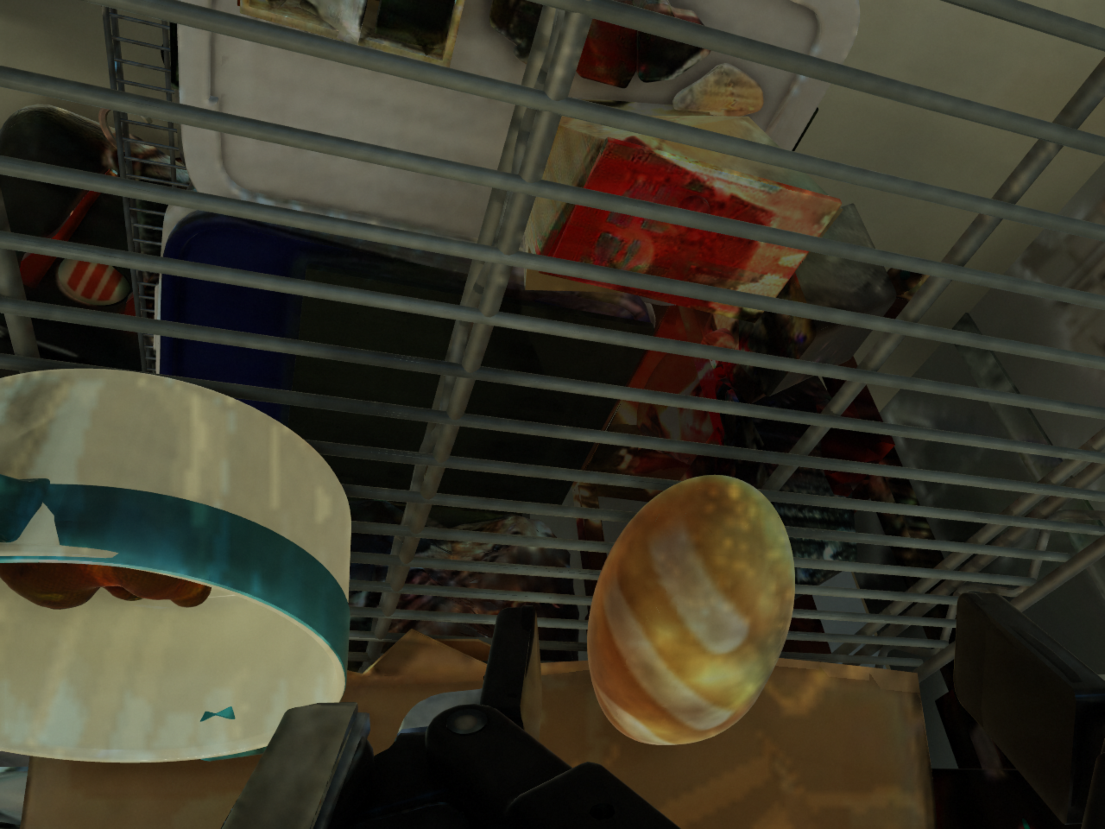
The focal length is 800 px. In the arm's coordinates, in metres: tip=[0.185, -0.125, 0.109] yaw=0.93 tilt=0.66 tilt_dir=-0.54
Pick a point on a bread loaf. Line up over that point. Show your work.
Bread loaf: pixel (679, 600)
Where the gripper would land: (666, 351)
Offset right in the image ≈ -0.004 m
Offset up in the image ≈ -0.044 m
Image right, in the arm's axes = (cos(yaw), sin(yaw)) = (cos(0.93), sin(0.93)) = (0.598, 0.802)
Image up, in the arm's axes = (-sin(yaw), cos(yaw)) = (-0.802, 0.598)
Move = offset right × image right + offset up × image up = -0.004 × (0.598, 0.802) + (-0.044) × (-0.802, 0.598) = (0.033, -0.030) m
Goal = tip + move = (0.185, -0.125) + (0.033, -0.030) = (0.218, -0.155) m
Distance to move = √(0.033² + (-0.030)²) = 0.045 m
Lined up to begin with (within 0.02 m)? 0.045 ≥ 0.02, so no
